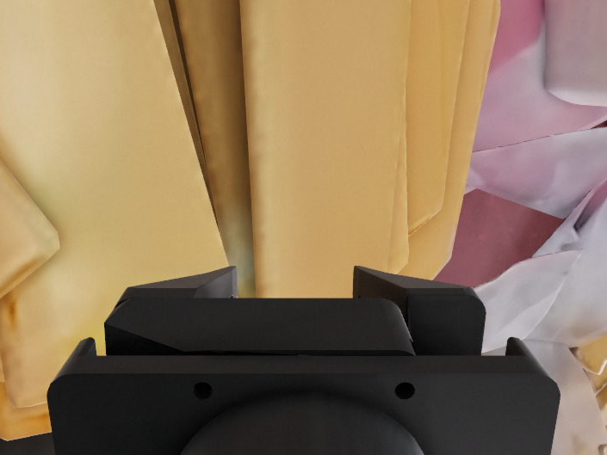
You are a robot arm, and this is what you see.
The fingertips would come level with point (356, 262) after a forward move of 5.0 inches.
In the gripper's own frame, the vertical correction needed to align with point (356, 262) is 2.1 inches down.
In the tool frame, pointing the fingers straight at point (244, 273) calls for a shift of 1.2 inches left and 2.0 inches down.
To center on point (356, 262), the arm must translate right.
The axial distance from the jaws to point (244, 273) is 4.2 inches.
